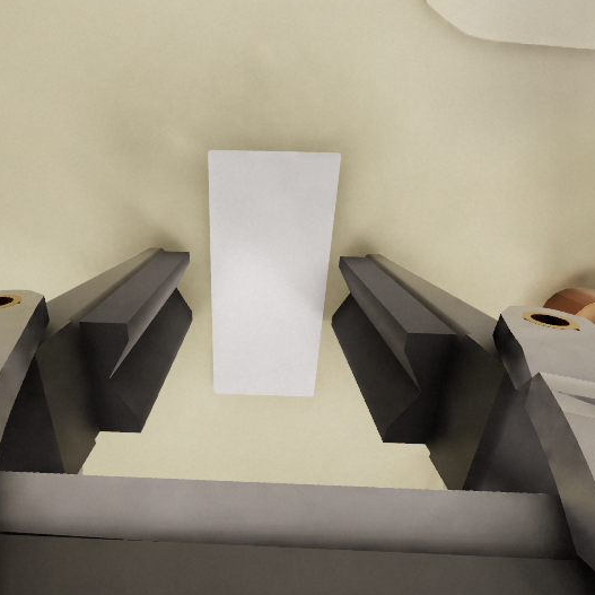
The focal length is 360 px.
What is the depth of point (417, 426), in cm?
6.3
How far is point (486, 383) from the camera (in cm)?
4.8
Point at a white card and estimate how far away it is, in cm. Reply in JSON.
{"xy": [252, 227], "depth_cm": 10.0}
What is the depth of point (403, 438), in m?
0.064
